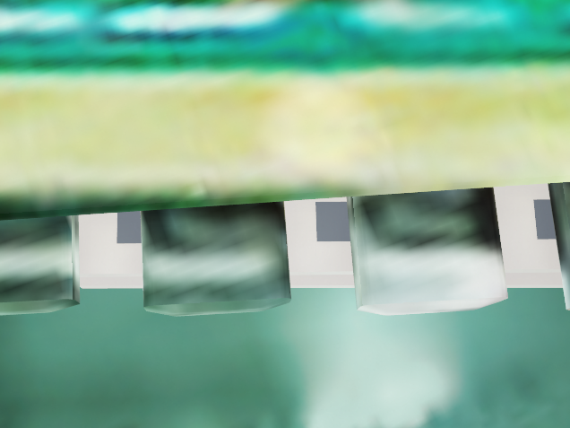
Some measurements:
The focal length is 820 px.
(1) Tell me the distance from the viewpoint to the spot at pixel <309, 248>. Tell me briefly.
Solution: Maybe 3.5 inches.
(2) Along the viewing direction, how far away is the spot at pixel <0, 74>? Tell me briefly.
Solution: 3.2 inches from the camera.
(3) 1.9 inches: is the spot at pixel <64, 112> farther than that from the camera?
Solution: Yes.
